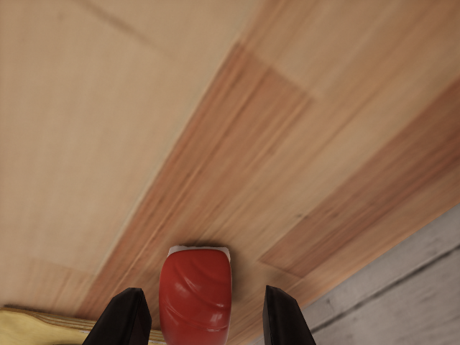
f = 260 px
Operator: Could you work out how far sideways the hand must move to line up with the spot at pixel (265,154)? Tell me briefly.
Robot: Roughly 0.02 metres right for the spot at pixel (265,154).
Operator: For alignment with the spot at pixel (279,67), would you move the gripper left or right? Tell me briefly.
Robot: Going by the photo, right.
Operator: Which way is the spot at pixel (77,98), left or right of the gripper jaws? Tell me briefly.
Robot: Should be left.
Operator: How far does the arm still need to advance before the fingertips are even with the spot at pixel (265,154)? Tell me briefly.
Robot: About 0.01 metres along the axis.
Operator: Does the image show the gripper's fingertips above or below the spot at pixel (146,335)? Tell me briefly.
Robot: In the image, the gripper's fingertips are above the spot at pixel (146,335).
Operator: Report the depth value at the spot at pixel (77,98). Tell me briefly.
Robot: Approximately 0.08 metres.
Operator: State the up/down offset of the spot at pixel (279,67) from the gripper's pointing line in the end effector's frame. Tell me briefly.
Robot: 0.10 metres up in the tool frame.
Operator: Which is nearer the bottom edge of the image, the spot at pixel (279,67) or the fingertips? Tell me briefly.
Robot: The fingertips are closer to the bottom edge than the spot at pixel (279,67).
